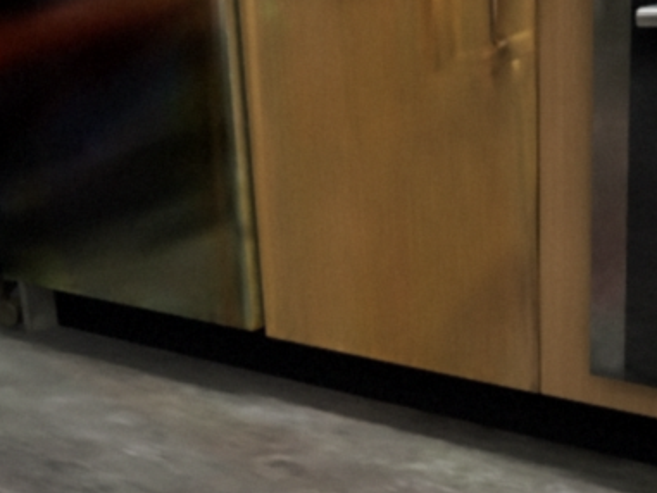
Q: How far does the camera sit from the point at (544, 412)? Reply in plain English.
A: 155 centimetres from the camera.
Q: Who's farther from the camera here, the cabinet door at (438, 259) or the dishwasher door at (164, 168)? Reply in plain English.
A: The dishwasher door is the farther one.
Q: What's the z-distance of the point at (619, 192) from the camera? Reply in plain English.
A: The point at (619, 192) sits about 128 centimetres away.
